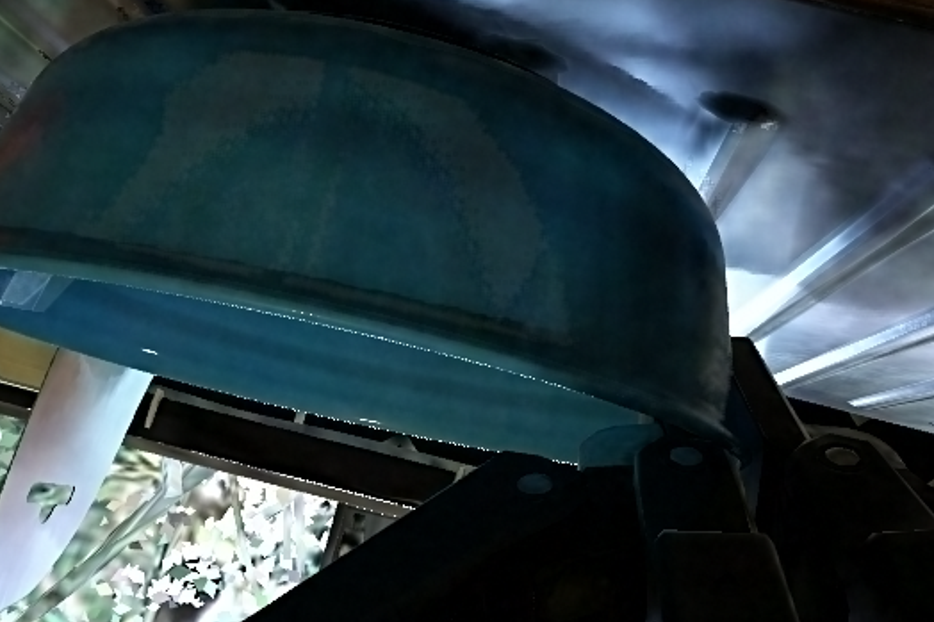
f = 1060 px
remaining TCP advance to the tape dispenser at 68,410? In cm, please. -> 6.3 cm.
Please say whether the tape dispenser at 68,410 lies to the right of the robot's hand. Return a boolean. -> False
